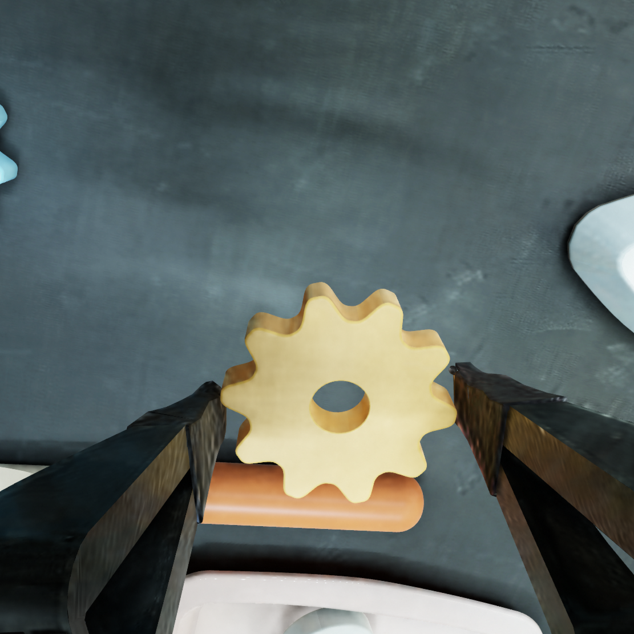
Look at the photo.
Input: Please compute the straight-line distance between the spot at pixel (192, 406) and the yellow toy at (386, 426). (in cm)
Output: 4.4 centimeters
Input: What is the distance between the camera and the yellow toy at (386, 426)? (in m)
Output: 0.144 meters
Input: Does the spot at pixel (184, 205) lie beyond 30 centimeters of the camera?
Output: No
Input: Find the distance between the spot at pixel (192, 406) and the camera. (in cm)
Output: 13.3 centimeters
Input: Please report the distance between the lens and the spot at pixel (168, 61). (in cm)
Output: 17.3 centimeters
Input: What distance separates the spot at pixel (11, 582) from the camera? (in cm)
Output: 7.4 centimeters
